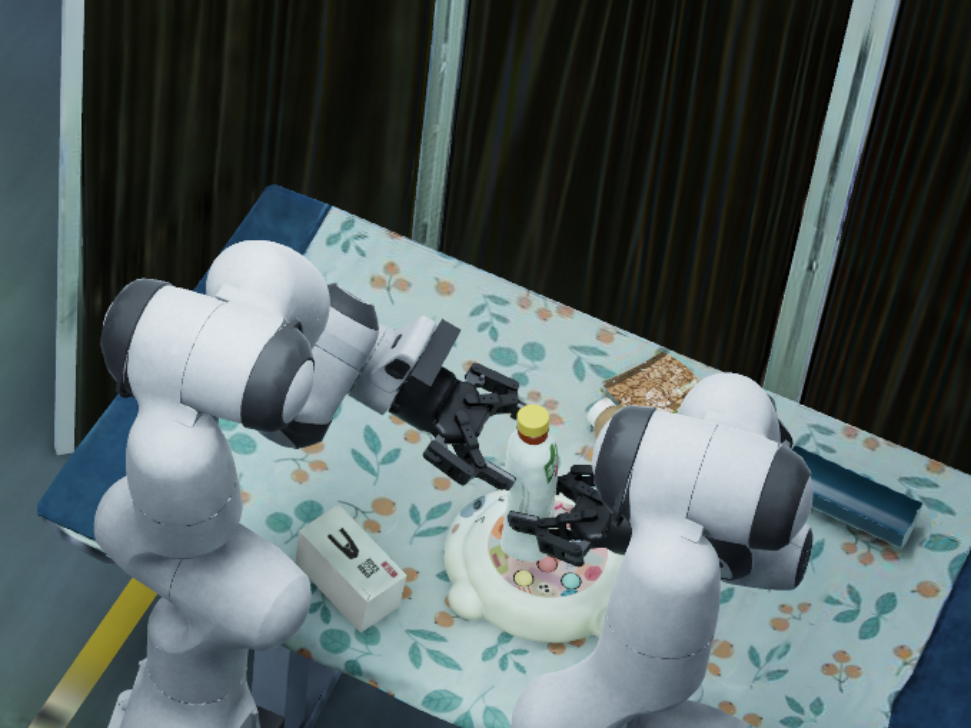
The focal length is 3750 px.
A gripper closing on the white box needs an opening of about 9 cm.
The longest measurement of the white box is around 14 cm.
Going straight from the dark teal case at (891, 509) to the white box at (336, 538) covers 68 cm.
